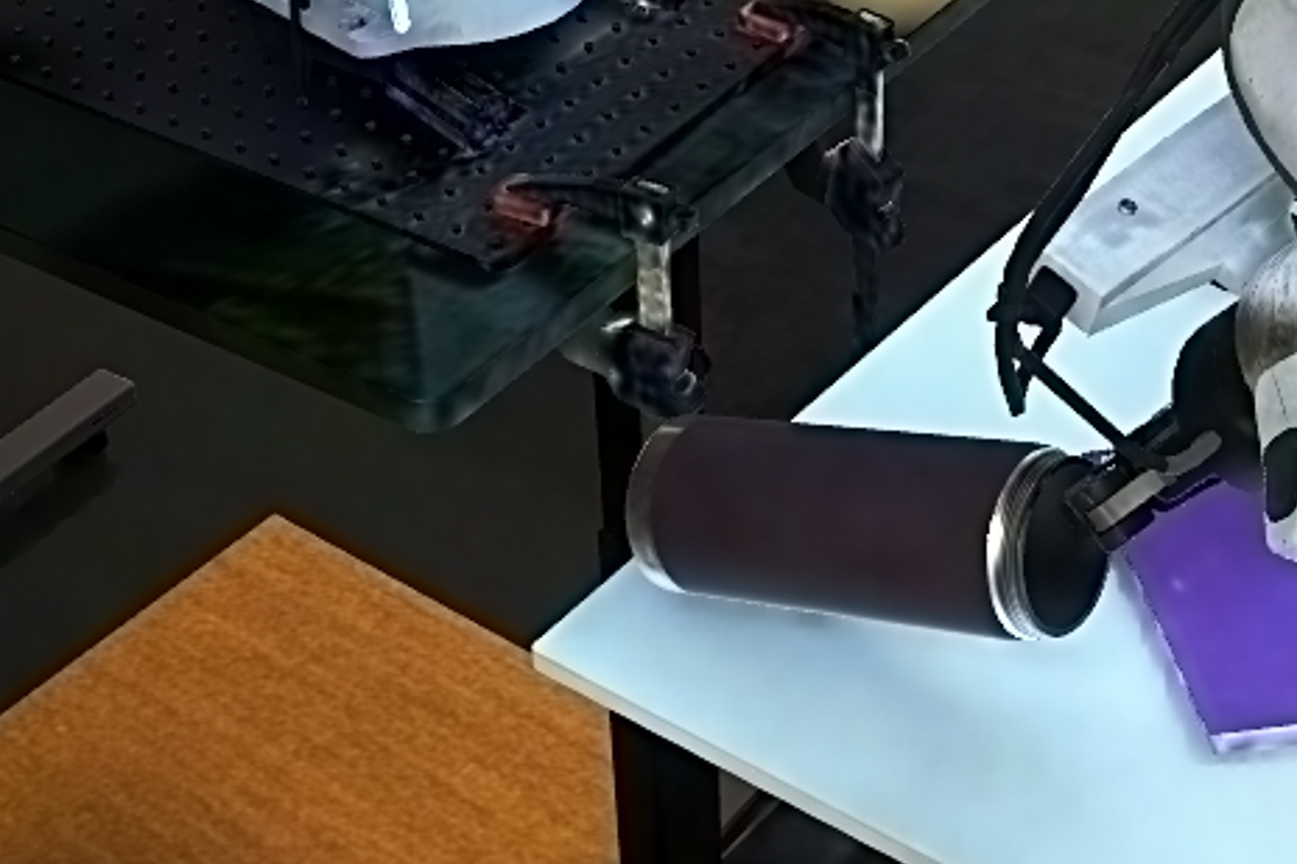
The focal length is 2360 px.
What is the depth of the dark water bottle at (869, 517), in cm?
103.9
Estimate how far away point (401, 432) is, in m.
2.444
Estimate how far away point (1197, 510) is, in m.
1.151
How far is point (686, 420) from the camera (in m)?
1.119
